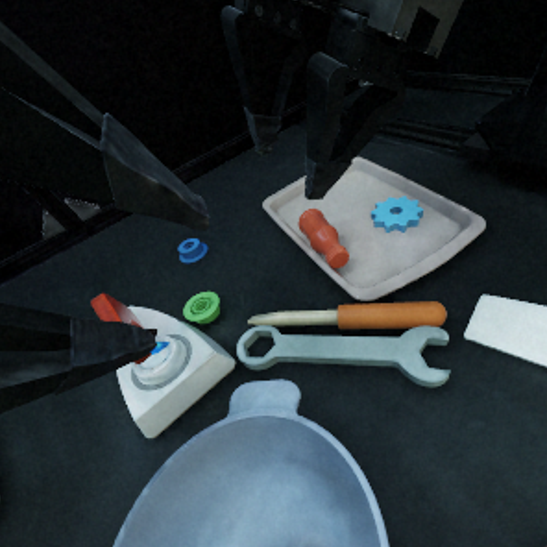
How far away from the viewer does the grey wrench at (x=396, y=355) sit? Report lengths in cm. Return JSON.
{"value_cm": 18}
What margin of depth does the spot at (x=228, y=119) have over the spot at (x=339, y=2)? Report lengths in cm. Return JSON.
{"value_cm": 40}
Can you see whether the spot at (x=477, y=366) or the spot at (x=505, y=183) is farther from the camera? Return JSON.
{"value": "spot at (x=505, y=183)"}
